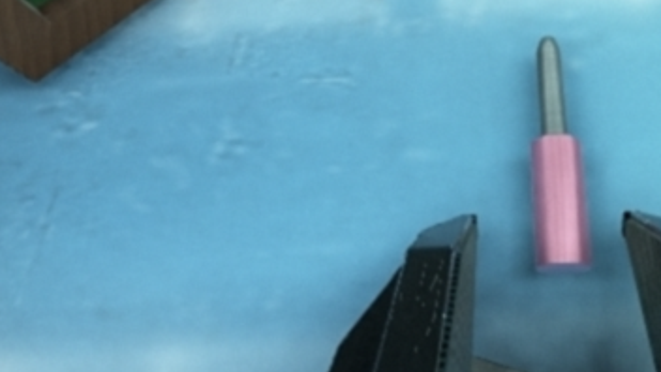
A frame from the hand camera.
- How far are the point at [524, 124] and the pin at pixel [558, 215] from each other?
- about 29 millimetres
- Of the point at [387, 113] and the pin at pixel [558, 215], which one is farther from the camera?
- the point at [387, 113]
- Where along the depth axis is the point at [622, 46], counting from the camera?
- about 111 millimetres
- What's the camera's distance to the point at [489, 190]?
- about 111 millimetres
- Am I right that the point at [438, 339] is closer to the camera than the point at [248, 324], or not? Answer yes or no.
- yes
- Please tell me the depth of the point at [250, 307] as seen from the camera.
- about 121 millimetres
